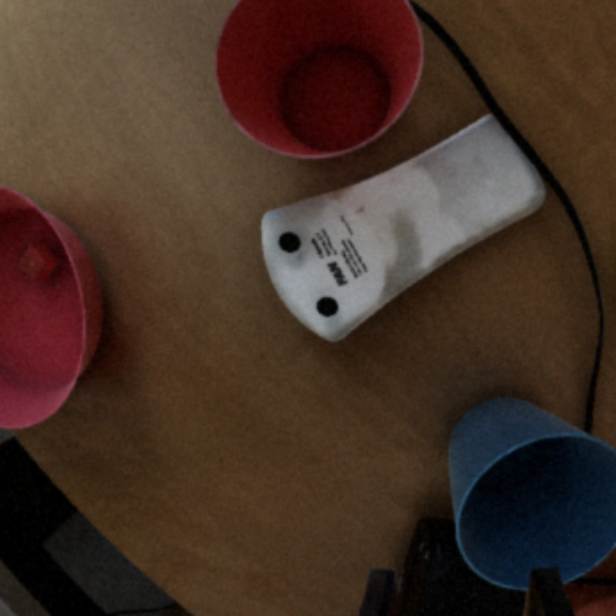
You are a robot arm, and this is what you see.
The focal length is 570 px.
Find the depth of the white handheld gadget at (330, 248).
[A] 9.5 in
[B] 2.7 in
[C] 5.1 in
[A]
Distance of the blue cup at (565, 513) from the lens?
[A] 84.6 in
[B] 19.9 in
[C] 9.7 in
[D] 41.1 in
[C]
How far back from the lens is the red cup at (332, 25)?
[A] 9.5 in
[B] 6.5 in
[A]
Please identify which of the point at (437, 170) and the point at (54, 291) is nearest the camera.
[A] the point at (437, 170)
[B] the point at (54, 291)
[A]
